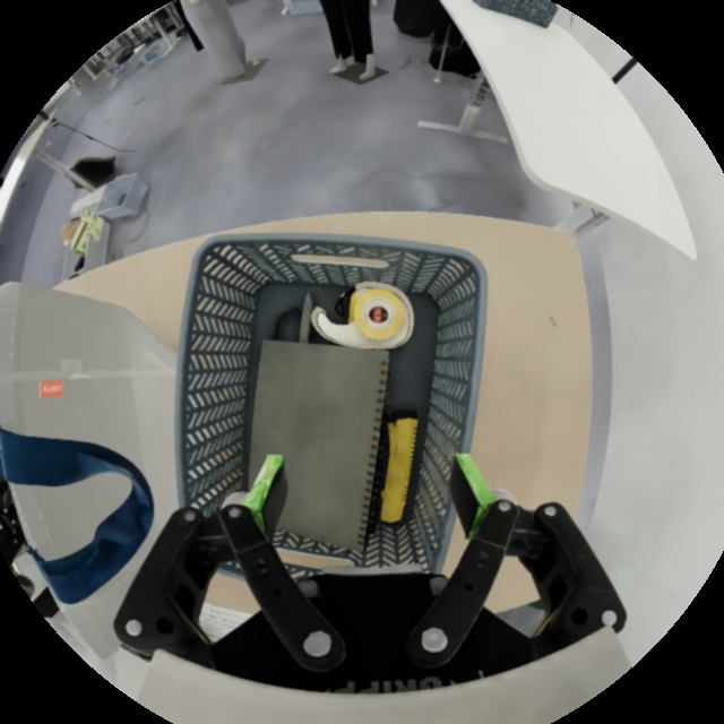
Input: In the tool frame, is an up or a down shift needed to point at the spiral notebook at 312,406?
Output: It's down in the gripper's frame.
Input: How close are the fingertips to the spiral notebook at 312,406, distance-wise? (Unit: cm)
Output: approx 14.2 centimeters
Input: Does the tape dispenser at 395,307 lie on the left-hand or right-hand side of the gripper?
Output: Right, I think.
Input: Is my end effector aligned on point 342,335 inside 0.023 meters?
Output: no
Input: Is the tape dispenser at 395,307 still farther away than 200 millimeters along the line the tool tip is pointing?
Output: no
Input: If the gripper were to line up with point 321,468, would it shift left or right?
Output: Left, judging by the image.
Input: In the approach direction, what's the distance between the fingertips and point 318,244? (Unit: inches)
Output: I'd say 3.8 inches.
